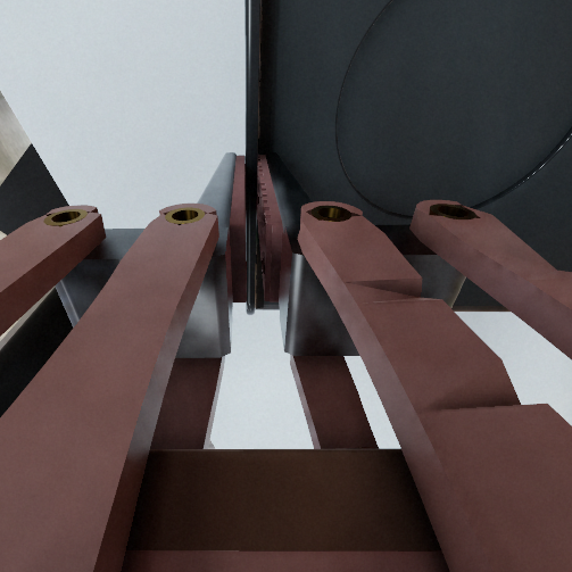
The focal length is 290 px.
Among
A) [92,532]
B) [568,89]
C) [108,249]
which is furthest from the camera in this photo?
[568,89]

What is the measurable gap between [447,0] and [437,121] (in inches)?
1.27

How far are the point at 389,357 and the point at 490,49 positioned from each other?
114 mm

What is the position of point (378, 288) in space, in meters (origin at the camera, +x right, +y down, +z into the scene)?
(0.009, -0.001, 0.032)

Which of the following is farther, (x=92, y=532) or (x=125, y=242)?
(x=125, y=242)

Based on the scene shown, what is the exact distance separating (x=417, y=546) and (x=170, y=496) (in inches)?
0.58

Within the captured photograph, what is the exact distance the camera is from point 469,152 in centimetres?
10.9

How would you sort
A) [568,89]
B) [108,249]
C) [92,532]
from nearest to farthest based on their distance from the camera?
[92,532] → [108,249] → [568,89]

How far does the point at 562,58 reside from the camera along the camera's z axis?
9.3cm

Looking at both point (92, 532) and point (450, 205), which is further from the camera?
point (450, 205)

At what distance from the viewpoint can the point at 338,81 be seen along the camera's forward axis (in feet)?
0.28

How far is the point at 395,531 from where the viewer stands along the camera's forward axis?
20 mm

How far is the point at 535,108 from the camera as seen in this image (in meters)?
0.10

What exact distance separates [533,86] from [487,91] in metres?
0.01

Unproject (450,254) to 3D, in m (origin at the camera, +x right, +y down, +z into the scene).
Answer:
(0.021, -0.005, 0.042)

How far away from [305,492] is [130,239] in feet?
0.13

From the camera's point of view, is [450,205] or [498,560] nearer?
[498,560]

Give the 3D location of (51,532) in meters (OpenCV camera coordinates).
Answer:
(-0.011, 0.011, 0.014)

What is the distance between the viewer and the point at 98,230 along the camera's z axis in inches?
1.57

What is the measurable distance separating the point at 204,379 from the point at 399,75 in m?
0.10

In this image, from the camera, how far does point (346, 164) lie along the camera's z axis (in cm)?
10.5

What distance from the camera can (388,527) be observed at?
0.02 meters

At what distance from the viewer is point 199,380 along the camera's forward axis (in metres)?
0.05
